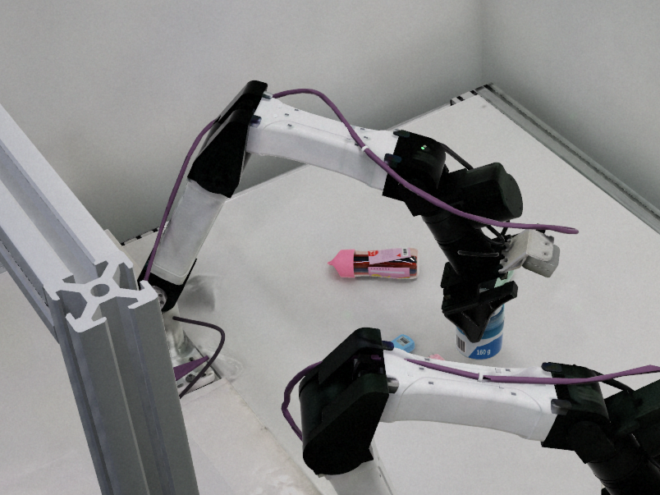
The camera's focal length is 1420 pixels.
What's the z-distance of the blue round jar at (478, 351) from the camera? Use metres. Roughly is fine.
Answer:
1.9 metres.
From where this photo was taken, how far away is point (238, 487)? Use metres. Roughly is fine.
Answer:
1.9 metres.
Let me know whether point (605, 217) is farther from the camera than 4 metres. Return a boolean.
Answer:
False
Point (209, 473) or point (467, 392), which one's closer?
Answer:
Point (467, 392).
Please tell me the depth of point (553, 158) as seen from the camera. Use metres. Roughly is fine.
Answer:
2.4 metres.
